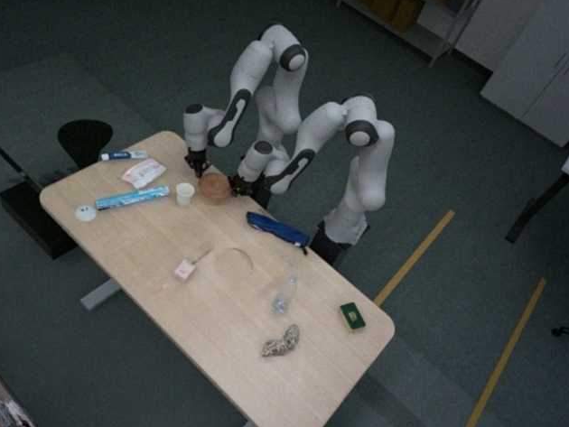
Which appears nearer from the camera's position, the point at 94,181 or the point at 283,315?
the point at 283,315

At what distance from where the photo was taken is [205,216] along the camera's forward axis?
6.679 ft

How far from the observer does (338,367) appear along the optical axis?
1.759m

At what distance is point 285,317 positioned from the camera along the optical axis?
72.17 inches

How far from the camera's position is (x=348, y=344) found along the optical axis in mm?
1829

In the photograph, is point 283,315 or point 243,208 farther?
point 243,208

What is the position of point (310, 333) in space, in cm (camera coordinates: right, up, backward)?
(9.7, -45.3, -181.7)

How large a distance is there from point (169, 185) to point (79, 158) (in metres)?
0.622

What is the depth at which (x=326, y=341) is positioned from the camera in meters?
1.813

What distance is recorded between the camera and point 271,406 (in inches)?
63.40

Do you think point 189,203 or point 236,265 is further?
point 189,203

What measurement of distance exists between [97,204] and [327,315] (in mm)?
1003

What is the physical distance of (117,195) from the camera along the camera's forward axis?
6.521 ft

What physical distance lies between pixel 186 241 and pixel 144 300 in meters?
0.305

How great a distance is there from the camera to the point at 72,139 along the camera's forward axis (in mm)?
2451

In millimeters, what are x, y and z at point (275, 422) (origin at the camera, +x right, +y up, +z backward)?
(-28, -686, -1583)

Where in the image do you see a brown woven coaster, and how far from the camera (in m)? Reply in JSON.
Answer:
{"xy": [210, 183], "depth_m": 2.086}

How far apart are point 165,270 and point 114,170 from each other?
545 mm
